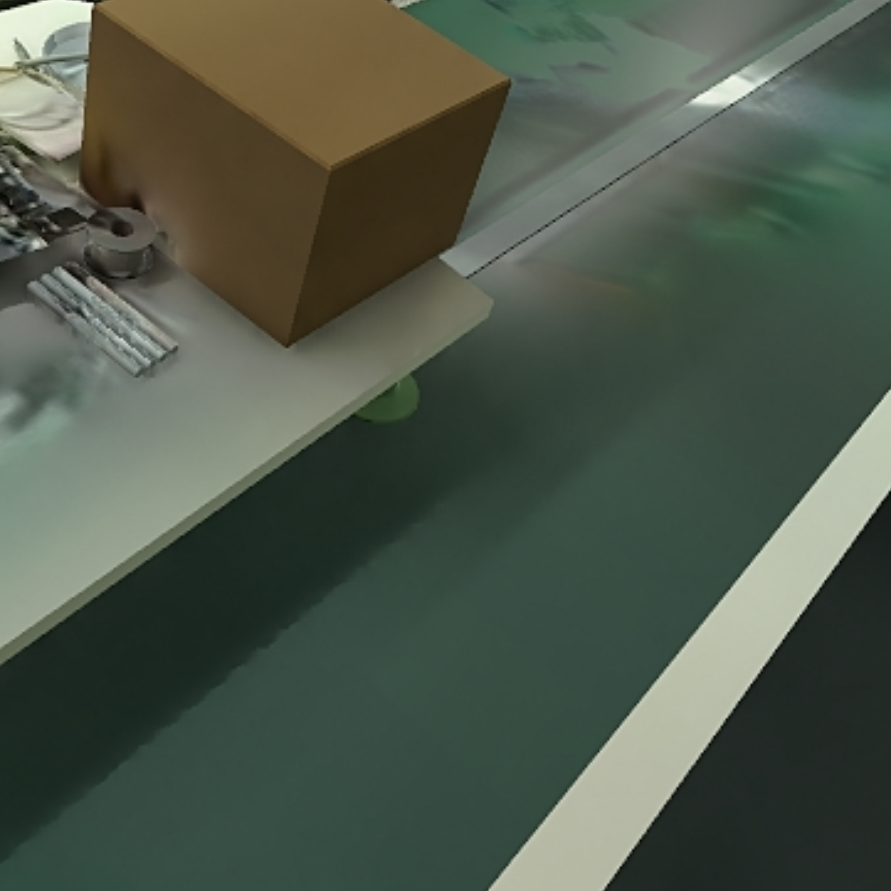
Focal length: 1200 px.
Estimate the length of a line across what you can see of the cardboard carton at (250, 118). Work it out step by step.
Physical span ≈ 28.3 cm
Edge pixels: (91, 17), (450, 246)
Apparent span = sqrt((450 - 91)^2 + (246 - 17)^2) = 426 px
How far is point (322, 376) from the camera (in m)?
0.74
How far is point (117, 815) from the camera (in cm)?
61.2
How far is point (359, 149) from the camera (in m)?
0.68
